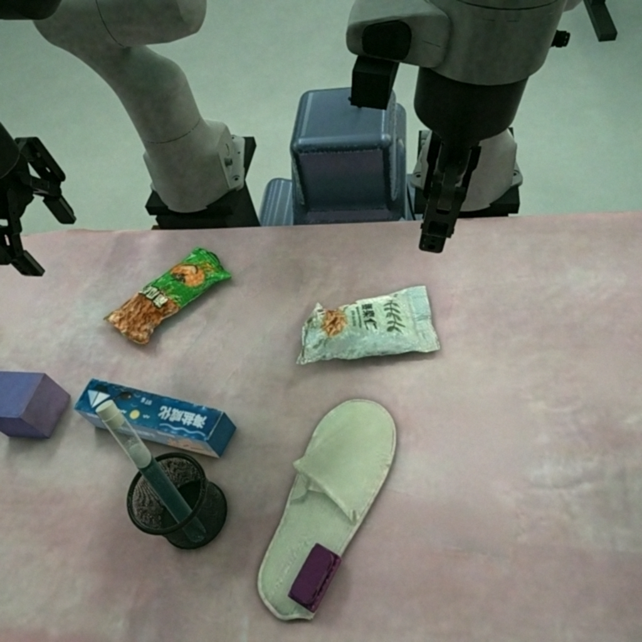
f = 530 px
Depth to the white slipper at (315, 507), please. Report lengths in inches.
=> The camera sees the white slipper at (315, 507) at a depth of 25.1 inches.
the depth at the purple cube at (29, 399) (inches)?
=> Measured from the camera, the purple cube at (29, 399) is 28.0 inches away.
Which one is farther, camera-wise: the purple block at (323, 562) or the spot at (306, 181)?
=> As for the purple block at (323, 562) and the spot at (306, 181), the farther away is the spot at (306, 181).
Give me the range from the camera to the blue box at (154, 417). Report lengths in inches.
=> The camera sees the blue box at (154, 417) at a depth of 26.9 inches.
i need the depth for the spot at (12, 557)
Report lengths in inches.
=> The spot at (12, 557) has a depth from the camera of 26.1 inches.
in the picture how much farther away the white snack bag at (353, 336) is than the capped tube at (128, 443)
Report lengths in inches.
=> The depth of the white snack bag at (353, 336) minus the depth of the capped tube at (128, 443) comes out to 6.4 inches.
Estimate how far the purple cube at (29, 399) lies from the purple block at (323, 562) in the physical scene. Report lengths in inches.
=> The direct distance between the purple block at (323, 562) and the purple cube at (29, 399) works out to 17.7 inches.
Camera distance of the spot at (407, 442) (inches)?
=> The camera's distance to the spot at (407, 442) comes out to 26.5 inches.
